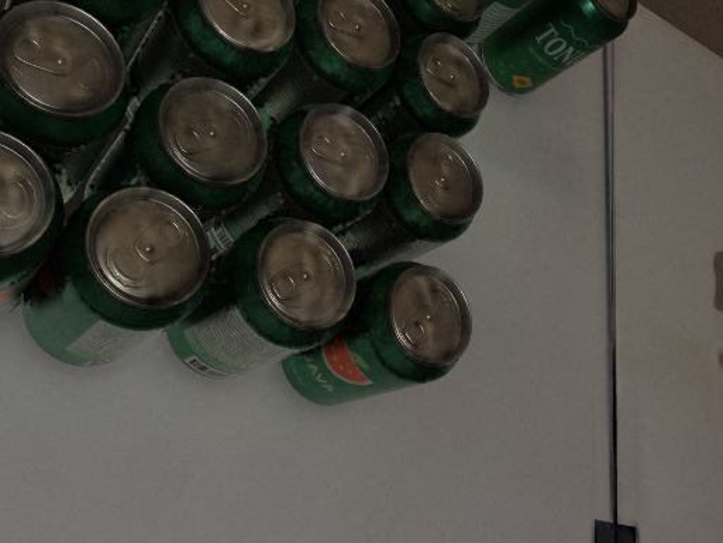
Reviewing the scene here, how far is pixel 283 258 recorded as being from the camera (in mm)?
362

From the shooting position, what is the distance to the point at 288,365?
1.506 ft

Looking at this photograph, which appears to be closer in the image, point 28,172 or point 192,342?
point 28,172

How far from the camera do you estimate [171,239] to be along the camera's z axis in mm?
334

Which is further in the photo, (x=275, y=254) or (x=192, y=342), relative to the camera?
(x=192, y=342)

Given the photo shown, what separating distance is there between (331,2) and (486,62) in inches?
10.03

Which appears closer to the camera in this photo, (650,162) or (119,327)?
(119,327)

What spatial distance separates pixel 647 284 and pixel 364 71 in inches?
15.80

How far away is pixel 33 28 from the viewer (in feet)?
1.069

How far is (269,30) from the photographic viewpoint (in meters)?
0.394

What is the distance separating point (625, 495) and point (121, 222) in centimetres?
47.3

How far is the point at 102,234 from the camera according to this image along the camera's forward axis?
12.52 inches

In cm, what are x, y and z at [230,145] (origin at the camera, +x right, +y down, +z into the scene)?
(-6.2, -5.9, 36.3)

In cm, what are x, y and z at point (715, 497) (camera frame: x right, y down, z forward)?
(31.2, 19.9, 67.6)

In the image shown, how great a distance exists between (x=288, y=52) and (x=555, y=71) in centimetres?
29.8

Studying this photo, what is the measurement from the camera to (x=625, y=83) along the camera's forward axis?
2.529ft

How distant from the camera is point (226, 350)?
0.390 metres

